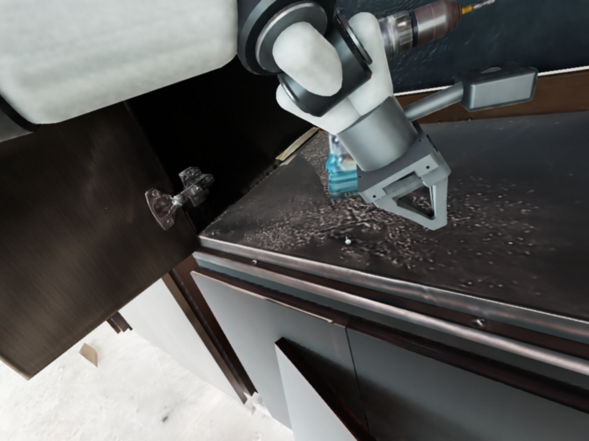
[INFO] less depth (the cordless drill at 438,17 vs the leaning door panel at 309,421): the cordless drill
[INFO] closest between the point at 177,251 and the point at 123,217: the point at 123,217
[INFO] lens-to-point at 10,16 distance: 0.11 m
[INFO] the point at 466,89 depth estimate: 0.24 m
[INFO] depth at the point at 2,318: 0.29 m
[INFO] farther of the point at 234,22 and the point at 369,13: the point at 369,13
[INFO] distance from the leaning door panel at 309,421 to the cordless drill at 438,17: 0.54 m
